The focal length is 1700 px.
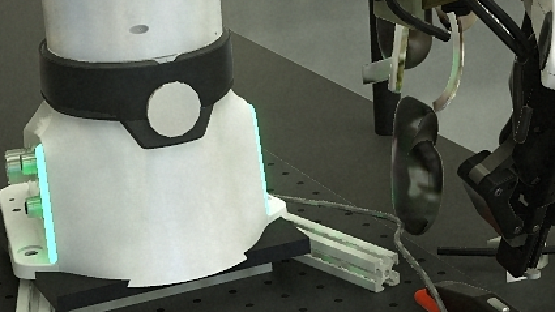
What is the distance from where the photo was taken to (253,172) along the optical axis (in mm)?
1100

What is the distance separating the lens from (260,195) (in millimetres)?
1109

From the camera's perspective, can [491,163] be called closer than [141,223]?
Yes

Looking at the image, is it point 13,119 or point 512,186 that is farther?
point 13,119

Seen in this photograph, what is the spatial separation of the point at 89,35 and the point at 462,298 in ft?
0.89

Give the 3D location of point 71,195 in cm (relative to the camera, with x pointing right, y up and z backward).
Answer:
(-12.7, -2.4, -105.0)

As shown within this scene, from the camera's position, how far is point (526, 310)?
1.07 metres

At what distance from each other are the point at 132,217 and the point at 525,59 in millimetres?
270

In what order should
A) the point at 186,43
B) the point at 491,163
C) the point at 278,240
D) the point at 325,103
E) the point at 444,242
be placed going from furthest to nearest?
the point at 325,103, the point at 444,242, the point at 278,240, the point at 186,43, the point at 491,163

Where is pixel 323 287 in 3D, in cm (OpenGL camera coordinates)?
(2.9, -8.5, -109.7)

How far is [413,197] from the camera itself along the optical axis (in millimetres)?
1105

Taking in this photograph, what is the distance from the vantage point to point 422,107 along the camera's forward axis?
109.8 centimetres

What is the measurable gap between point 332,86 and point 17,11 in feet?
1.58

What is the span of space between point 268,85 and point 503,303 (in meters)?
0.60

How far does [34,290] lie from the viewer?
1.08 meters

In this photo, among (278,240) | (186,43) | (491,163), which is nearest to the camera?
(491,163)

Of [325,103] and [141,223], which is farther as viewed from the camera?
[325,103]

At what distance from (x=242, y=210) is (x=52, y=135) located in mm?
129

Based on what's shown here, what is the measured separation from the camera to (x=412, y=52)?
3.532 ft

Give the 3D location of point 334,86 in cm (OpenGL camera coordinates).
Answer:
(5.2, 6.2, -153.5)

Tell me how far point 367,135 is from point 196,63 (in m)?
0.40

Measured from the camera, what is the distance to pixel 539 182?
98.1cm

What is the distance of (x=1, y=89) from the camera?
5.223 ft
